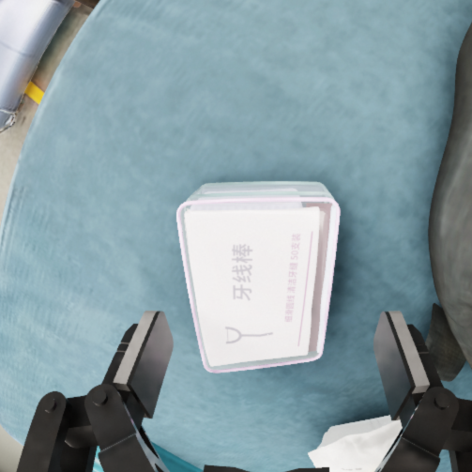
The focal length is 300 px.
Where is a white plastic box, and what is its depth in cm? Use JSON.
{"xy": [262, 226], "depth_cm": 11.4}
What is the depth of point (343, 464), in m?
0.201
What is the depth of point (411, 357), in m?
0.091
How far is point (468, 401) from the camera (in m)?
0.079
